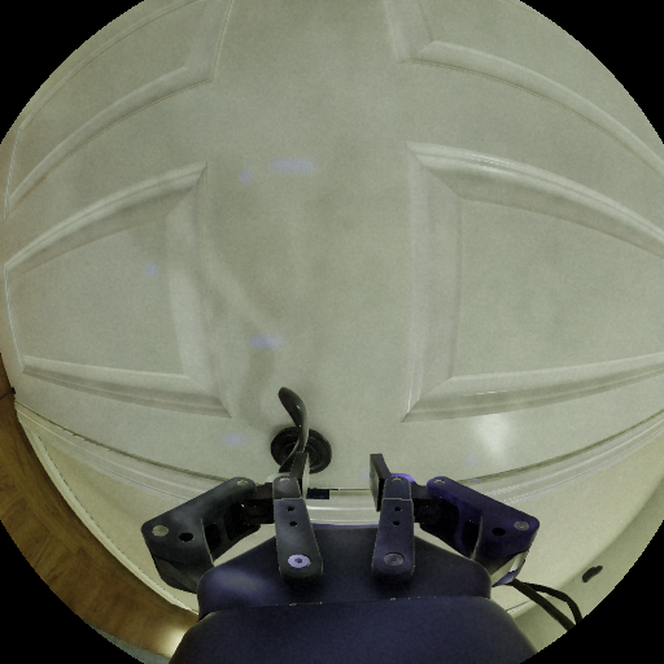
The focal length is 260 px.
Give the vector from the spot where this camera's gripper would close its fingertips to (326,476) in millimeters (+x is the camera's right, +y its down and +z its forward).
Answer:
(-11, 79, 116)

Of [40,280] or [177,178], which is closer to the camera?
[177,178]

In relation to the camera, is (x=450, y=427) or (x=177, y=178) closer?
(x=177, y=178)

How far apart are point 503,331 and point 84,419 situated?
606 millimetres

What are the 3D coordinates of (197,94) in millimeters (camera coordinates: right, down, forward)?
(-134, -237, 160)

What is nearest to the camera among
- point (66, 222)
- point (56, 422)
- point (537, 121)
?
point (537, 121)

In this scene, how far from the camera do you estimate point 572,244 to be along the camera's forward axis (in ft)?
0.59

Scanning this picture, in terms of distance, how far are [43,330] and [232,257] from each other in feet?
1.35

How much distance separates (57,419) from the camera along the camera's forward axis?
1.009ft

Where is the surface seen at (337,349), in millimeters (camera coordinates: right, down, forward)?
(5, 15, 224)

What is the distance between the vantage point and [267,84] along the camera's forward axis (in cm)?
15.9

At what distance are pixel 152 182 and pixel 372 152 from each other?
215 mm

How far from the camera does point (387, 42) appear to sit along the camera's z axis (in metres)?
0.14

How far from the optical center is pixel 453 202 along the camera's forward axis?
0.19 m

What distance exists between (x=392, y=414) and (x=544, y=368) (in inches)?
6.98

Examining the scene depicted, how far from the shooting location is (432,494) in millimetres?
98

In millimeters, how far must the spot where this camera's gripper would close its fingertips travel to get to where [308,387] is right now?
95

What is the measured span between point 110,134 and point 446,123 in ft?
1.21

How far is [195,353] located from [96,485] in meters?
0.53

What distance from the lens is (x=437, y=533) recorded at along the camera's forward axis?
3.45 inches

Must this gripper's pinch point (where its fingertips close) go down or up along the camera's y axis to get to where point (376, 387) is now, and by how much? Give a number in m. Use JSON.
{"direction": "up", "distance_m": 0.035}

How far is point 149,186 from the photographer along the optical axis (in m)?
0.19

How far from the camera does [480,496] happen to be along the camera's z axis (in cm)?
8.1

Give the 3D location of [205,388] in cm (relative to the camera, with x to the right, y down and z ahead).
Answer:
(-13.4, 6.0, 25.3)

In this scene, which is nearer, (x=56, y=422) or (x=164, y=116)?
(x=164, y=116)

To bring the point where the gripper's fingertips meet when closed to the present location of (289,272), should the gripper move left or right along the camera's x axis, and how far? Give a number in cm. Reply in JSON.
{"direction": "left", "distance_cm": 3.8}

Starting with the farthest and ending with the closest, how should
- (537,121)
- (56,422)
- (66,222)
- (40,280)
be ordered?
1. (56,422)
2. (40,280)
3. (66,222)
4. (537,121)
